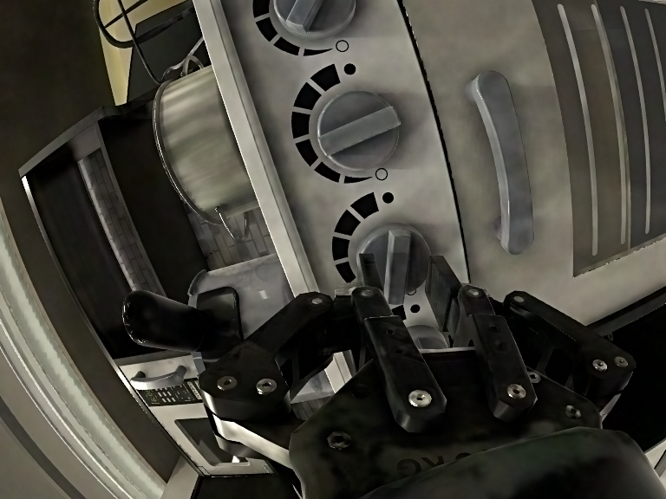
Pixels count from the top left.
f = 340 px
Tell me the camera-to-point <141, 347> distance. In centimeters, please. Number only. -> 42.7
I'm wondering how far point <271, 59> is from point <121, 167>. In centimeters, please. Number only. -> 27.8
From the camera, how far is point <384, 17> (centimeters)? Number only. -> 14.6
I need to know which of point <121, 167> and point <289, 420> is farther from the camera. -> point <121, 167>
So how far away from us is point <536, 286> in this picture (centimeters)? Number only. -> 20.0
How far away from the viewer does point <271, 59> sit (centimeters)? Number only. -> 15.6
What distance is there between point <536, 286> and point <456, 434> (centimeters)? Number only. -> 17.3
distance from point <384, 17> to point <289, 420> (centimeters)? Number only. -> 18.0
